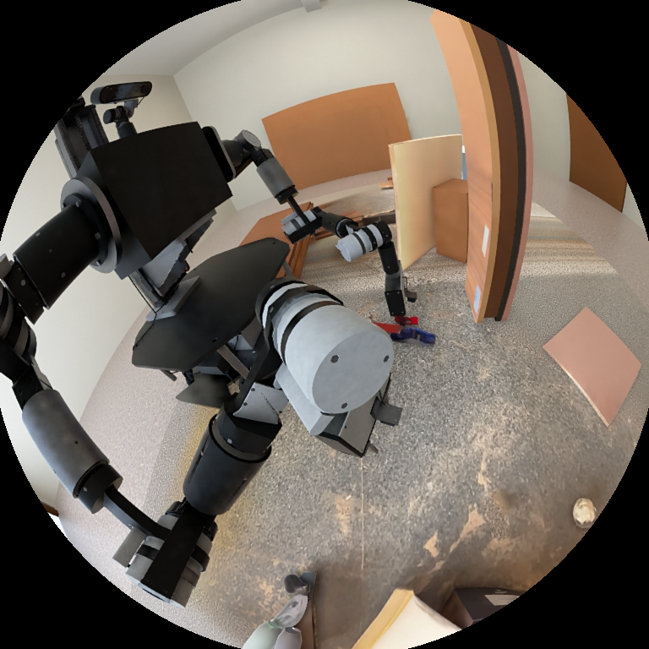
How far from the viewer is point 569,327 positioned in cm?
43.8

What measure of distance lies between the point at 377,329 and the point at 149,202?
45.4 cm

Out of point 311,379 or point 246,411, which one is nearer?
point 311,379

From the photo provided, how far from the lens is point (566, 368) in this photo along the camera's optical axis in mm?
377

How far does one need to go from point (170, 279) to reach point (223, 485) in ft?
1.99

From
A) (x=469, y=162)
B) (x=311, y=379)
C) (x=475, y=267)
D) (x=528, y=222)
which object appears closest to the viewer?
(x=311, y=379)

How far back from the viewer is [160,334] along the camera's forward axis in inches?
20.58

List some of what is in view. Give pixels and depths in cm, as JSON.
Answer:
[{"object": "flat square board", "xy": [579, 347], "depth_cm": 38.6}, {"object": "upright off-white panel", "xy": [416, 232], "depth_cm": 79.3}]

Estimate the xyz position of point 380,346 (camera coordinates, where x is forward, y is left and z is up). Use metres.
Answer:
(0.118, -0.029, -0.012)

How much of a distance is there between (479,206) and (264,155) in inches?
26.57

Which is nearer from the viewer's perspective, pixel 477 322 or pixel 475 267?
pixel 475 267

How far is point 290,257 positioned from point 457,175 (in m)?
0.87

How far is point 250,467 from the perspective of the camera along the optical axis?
158 mm

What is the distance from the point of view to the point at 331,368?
0.11m

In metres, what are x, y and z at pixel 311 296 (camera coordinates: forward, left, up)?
(0.153, 0.009, 0.019)

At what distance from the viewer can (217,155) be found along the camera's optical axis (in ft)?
1.52

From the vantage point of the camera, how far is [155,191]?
0.30 metres

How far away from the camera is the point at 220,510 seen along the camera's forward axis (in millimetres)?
167
